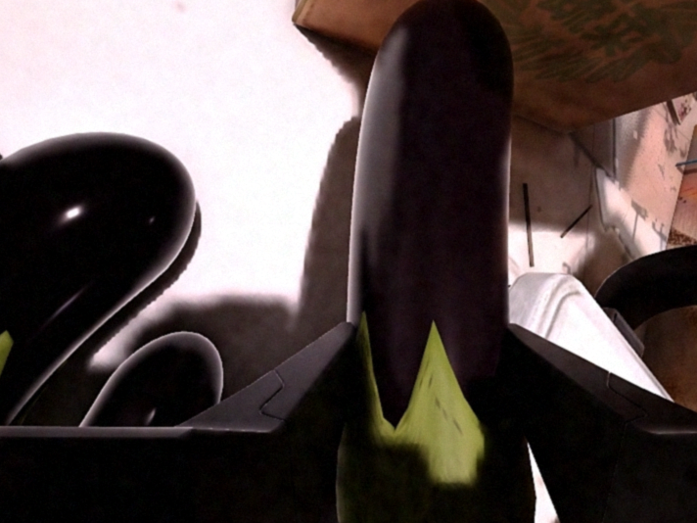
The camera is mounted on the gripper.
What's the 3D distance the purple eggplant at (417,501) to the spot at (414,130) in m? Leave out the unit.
0.097
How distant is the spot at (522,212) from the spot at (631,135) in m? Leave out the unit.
0.251
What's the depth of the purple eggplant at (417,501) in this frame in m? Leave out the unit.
0.074
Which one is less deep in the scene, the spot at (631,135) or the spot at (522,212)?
spot at (522,212)
